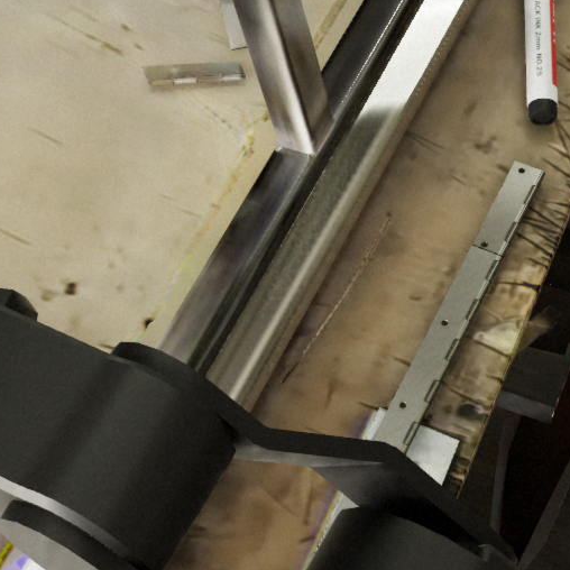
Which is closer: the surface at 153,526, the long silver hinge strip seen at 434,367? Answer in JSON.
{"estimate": "surface at 153,526"}
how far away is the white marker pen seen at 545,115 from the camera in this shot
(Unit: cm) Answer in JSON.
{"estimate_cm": 82.9}
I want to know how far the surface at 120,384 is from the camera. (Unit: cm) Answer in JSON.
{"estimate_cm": 34.0}
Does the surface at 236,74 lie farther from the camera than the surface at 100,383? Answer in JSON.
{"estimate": true}
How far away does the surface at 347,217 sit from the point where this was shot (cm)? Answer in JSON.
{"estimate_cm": 77.8}
